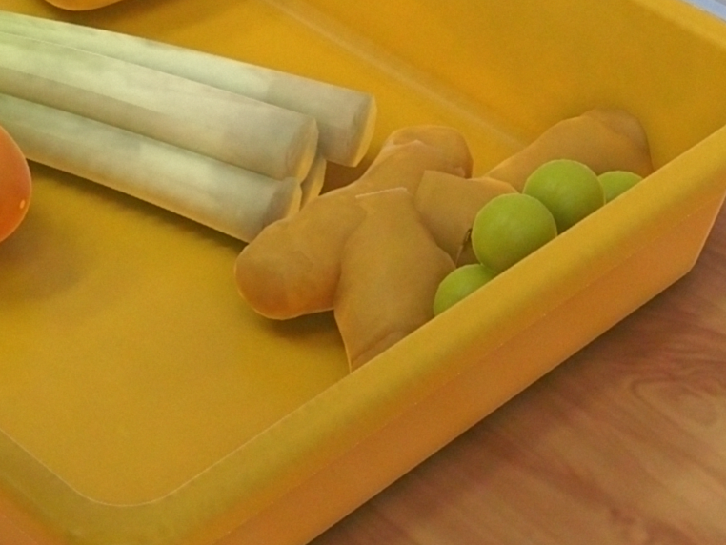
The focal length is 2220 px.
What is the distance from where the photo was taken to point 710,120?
611 mm

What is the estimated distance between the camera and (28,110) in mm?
633

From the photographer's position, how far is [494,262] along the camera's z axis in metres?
0.555

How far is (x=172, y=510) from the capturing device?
46.2 centimetres

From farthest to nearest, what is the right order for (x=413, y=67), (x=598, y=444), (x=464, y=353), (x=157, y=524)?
(x=413, y=67)
(x=598, y=444)
(x=464, y=353)
(x=157, y=524)

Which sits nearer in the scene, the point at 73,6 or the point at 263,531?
the point at 263,531

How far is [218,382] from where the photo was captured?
581 mm

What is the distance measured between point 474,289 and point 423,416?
3.6 centimetres

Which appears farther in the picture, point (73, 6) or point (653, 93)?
point (73, 6)

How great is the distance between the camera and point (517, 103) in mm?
659

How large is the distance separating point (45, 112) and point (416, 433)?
15.8 cm

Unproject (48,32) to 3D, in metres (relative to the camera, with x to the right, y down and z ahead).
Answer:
(-0.092, -0.070, 0.652)

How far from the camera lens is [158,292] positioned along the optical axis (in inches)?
23.91

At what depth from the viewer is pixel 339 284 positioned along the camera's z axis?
1.919 feet

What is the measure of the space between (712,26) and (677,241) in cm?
6.0

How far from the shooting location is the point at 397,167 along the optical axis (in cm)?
60.3

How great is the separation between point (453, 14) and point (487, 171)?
50 mm

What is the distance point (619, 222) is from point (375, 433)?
79 millimetres

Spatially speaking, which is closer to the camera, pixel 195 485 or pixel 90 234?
pixel 195 485

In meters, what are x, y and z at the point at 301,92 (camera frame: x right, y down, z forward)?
(-0.017, -0.051, 0.629)

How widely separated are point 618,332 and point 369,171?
0.266ft

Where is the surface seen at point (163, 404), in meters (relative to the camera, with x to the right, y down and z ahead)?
(-0.052, 0.034, 0.574)

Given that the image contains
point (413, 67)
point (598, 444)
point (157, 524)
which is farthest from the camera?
point (413, 67)
